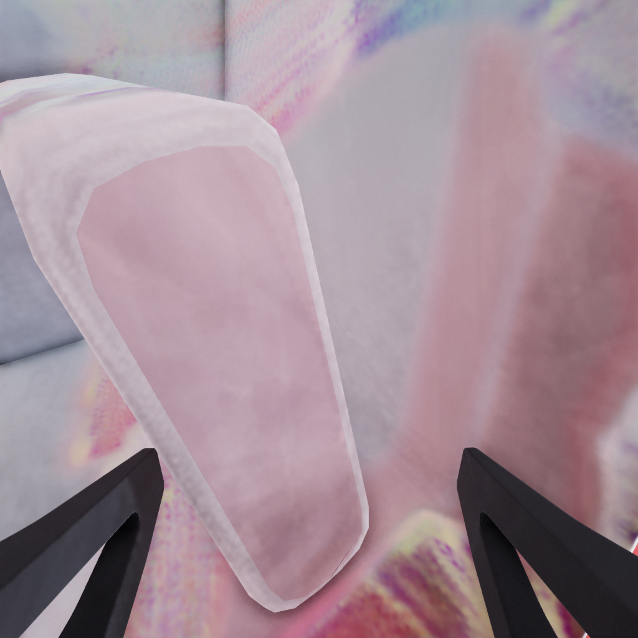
you need to point at pixel (410, 491) - up or down in your camera picture?
1: down
2: up
1
how far till the fingertips are even with pixel (172, 88)
1: 5.4 in
2: 9.8 in
1
In the gripper's camera frame: up or down to point at pixel (172, 88)?
1: up
2: down
1
How far in front of the end effector tip, along its axis, is pixel (575, 17)?
1: 1.1 in
2: 0.6 in
1
Going 2 in along the direction the fingers point: short of pixel (410, 491) still?
1: No
2: Yes
1
Compute the lateral displacement of pixel (172, 88) from the center of the fingertips.
1: 2.5 in right
2: 2.5 in left
2
